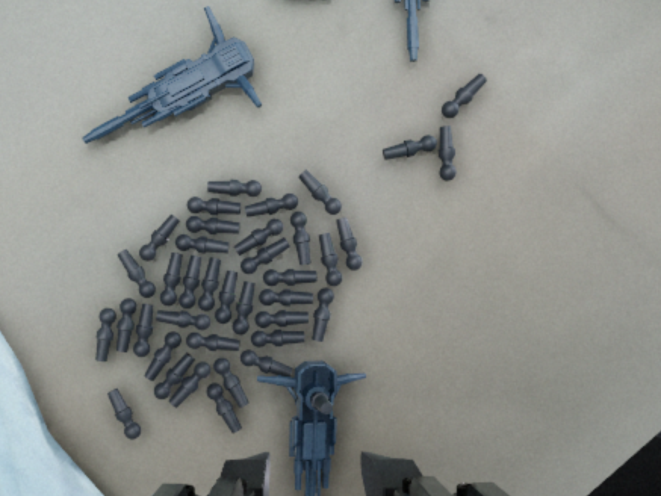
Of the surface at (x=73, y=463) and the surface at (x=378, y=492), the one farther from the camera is the surface at (x=73, y=463).
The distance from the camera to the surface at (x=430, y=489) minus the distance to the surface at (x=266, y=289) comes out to -13.0 cm.
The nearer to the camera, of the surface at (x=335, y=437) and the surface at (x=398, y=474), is the surface at (x=398, y=474).
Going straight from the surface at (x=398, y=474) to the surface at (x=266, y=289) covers 11.4 cm.
